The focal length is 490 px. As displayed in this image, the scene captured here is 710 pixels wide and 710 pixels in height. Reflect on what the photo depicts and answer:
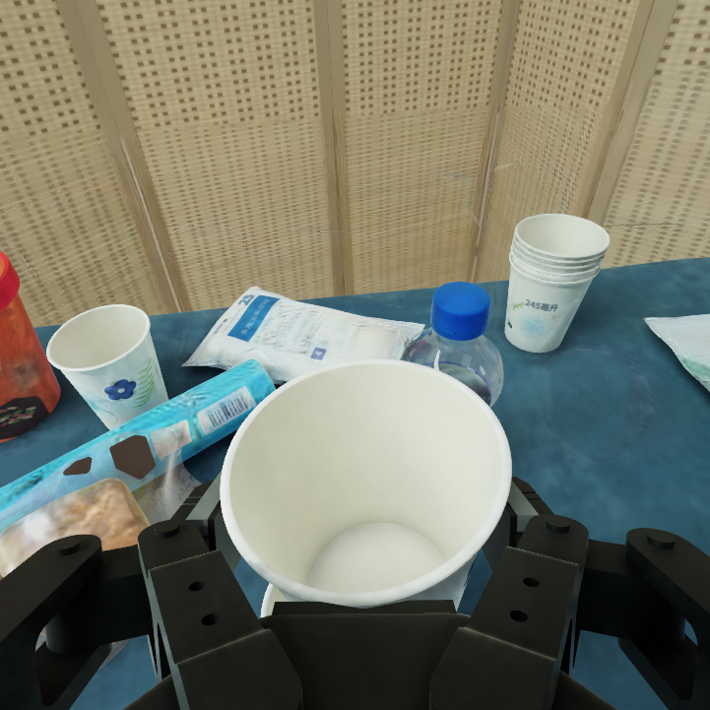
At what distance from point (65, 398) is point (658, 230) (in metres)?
1.111

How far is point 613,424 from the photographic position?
0.385 meters

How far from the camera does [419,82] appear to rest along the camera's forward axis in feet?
4.104

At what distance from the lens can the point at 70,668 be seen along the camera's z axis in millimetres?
92

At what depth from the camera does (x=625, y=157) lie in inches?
38.57

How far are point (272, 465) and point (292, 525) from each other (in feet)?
0.096

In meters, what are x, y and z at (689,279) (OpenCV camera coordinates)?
(0.366, -0.083, 0.532)

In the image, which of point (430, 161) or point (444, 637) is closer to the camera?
point (444, 637)

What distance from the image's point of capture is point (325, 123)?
1.221m

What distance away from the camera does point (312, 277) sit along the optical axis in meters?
1.478

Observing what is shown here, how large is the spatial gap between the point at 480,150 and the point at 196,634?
1.566 metres

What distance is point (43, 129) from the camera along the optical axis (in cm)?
92.2

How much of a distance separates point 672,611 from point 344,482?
105 millimetres

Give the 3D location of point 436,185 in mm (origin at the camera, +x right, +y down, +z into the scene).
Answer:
(244, -505, 1460)

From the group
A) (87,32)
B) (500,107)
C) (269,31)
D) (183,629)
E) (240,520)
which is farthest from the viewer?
(500,107)

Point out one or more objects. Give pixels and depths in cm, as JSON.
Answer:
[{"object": "white paper cup", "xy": [393, 443], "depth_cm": 16.6}]

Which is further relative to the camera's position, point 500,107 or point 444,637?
point 500,107

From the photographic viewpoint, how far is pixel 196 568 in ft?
0.270
